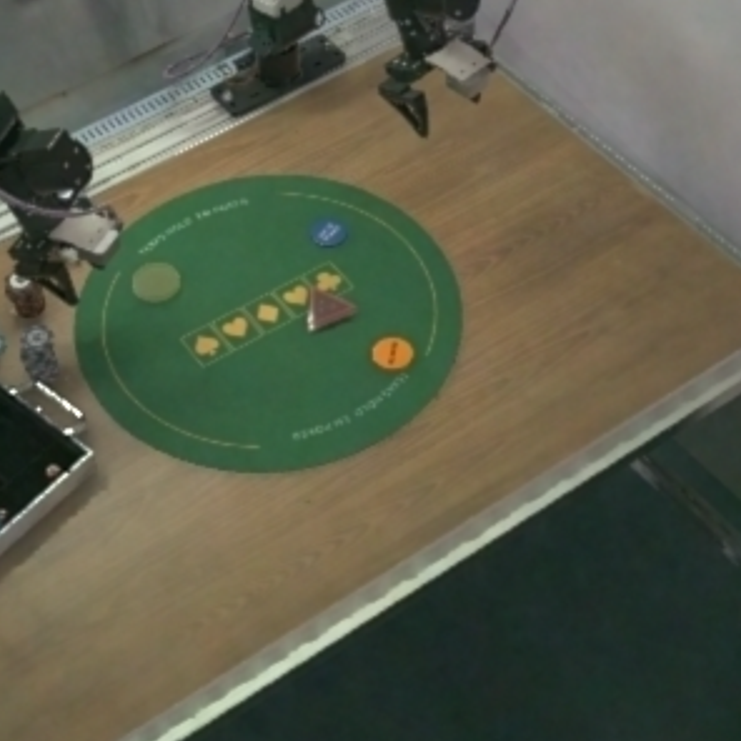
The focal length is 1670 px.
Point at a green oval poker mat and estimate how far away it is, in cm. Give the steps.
Pixel: (254, 384)
Edges: (75, 324), (463, 324)
Apparent size = 463 - 75 = 388 px
Real size ≈ 48.4 cm
Depth = focal length × real size / apparent size = 1670 × 48.4 / 388 = 208.3 cm
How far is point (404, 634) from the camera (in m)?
2.618
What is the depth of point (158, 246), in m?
2.190
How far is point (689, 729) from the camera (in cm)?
247.3
